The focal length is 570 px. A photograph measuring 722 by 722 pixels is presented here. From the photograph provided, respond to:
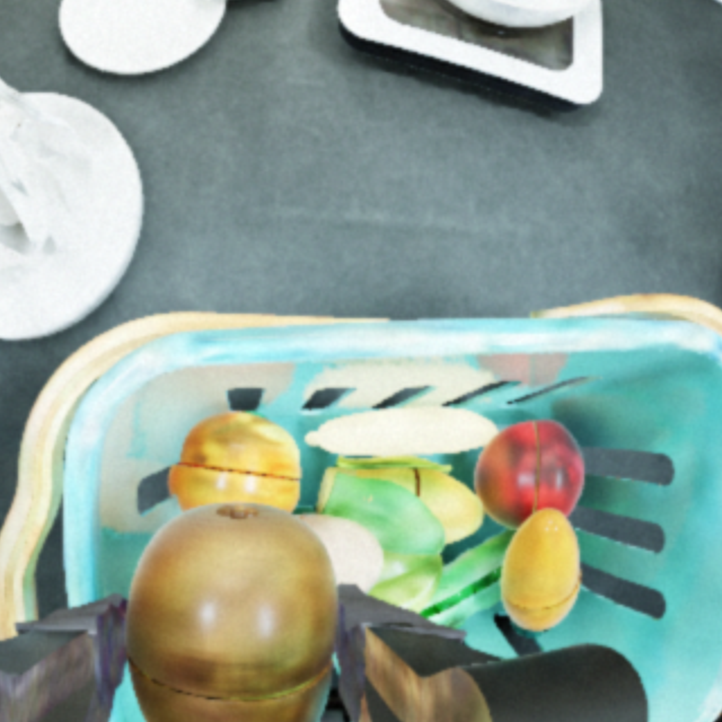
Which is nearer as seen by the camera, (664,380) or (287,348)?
(287,348)

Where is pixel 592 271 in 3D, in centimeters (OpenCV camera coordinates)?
(13.3, -4.5, 30.7)

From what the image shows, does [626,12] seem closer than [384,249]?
No

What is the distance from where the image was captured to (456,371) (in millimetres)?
183

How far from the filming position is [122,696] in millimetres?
153

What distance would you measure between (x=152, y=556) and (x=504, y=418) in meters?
0.222

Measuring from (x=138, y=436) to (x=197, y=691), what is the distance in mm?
107

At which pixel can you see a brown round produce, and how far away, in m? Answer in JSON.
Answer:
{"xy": [226, 700], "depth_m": 0.093}

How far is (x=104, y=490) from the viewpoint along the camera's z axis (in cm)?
15.5

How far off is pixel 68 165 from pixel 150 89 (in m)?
0.064

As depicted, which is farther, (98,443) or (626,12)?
(626,12)

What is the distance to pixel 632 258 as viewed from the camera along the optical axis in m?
0.311

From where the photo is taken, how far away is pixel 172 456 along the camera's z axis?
220 mm

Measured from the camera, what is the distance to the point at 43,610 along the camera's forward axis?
0.261 meters

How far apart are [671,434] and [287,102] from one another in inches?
9.79

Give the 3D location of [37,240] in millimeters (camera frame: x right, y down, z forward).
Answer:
(-123, -43, 189)

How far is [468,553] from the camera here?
0.917 ft

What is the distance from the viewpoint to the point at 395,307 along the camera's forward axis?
28.9 centimetres
